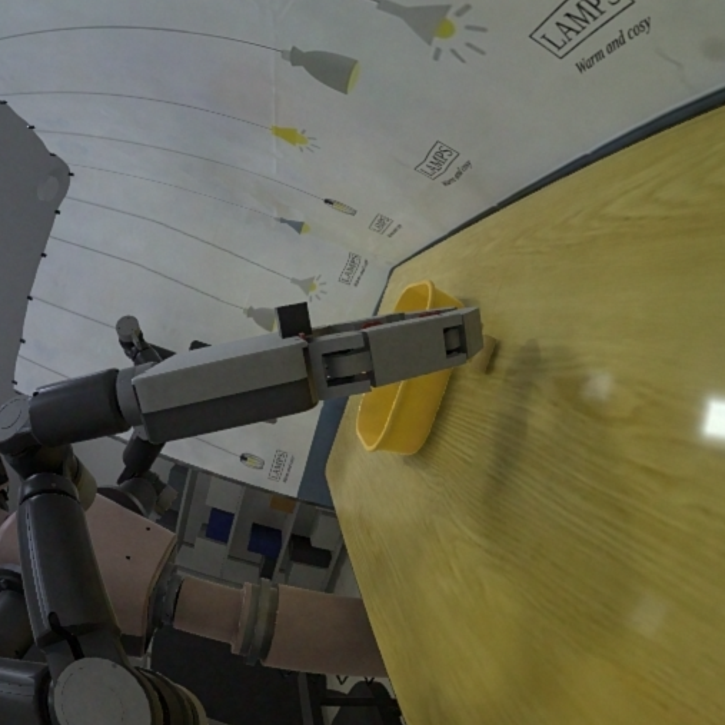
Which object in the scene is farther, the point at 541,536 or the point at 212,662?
the point at 212,662

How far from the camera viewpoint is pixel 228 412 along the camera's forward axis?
20.5 cm

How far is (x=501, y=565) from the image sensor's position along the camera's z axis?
0.850ft

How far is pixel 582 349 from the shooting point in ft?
0.847

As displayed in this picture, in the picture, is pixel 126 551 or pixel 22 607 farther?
pixel 126 551

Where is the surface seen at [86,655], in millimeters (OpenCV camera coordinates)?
(-172, 183, 134)

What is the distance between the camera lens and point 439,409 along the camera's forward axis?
0.475 metres

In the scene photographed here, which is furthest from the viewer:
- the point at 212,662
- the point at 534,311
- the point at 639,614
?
the point at 212,662

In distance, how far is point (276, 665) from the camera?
0.451 m

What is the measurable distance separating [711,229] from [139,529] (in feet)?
2.575

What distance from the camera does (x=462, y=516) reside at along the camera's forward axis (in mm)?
340

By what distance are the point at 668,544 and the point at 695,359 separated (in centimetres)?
10.5

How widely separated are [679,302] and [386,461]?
19.33 inches

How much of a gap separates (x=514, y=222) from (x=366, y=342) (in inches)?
12.40

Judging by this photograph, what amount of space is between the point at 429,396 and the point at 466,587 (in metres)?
0.239

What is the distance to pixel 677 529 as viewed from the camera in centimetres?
13.4

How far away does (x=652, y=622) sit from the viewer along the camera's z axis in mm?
120

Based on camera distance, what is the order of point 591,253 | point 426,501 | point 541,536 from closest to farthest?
point 541,536 → point 591,253 → point 426,501

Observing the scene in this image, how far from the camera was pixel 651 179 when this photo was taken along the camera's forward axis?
0.209 m

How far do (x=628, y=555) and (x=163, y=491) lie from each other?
960 mm

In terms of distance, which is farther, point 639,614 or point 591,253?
point 591,253

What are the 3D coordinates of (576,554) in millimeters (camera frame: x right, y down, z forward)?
(141, 126, 195)

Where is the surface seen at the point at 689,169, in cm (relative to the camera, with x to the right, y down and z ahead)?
(23.7, -14.0, 16.9)
